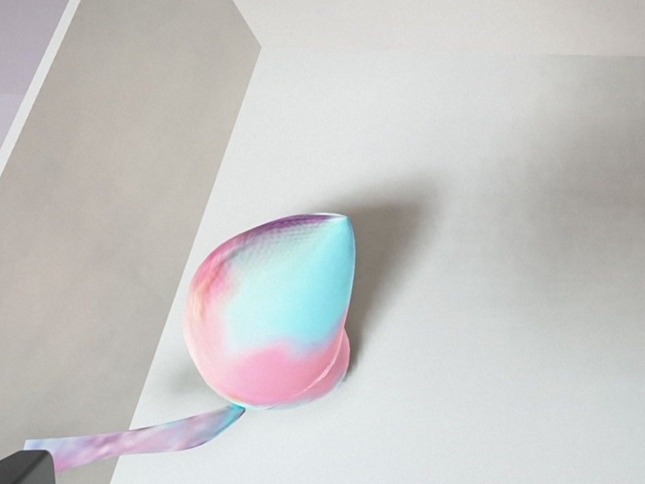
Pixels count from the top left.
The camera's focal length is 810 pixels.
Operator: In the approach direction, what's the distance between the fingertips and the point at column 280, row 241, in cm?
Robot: 20.1 cm more.
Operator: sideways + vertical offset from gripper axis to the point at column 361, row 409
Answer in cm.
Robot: Go 2.1 cm to the right and 10.8 cm down.
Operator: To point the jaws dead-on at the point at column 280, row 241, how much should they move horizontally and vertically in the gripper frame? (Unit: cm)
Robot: In the gripper's own frame, pointing the fingers straight at the point at column 280, row 241 calls for a shift of 1.6 cm to the left and 1.6 cm down.
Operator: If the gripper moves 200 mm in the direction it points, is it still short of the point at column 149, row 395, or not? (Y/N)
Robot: Y
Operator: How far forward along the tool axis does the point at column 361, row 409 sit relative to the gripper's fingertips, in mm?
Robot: About 250 mm.
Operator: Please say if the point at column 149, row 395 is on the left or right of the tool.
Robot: It's left for the point at column 149, row 395.
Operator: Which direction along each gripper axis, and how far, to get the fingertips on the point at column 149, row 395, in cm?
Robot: The hand-frame displacement from the fingertips to the point at column 149, row 395 is 8.4 cm to the left, 11.9 cm down and 29.1 cm forward.
